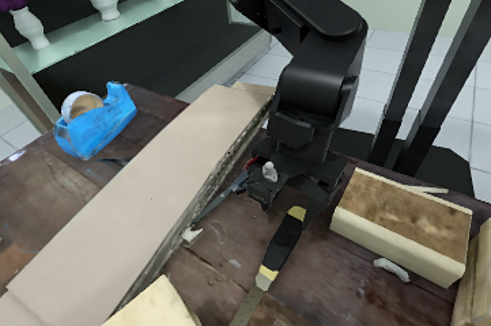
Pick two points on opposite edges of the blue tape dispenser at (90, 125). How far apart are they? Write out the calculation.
Actual size: about 19.1 cm
Edges: (62, 148), (129, 95)
Size in pixels = sqrt((129 - 62)^2 + (148 - 95)^2) = 85 px
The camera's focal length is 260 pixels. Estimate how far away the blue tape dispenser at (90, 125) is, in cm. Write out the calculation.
Depth = focal length * actual size / size in pixels = 260 * 19.1 / 85 = 58.4 cm
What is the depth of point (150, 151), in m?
0.515
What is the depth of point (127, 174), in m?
0.478
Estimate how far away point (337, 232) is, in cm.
38.8
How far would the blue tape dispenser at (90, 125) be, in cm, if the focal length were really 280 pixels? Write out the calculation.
Depth = focal length * actual size / size in pixels = 280 * 19.1 / 85 = 62.9 cm
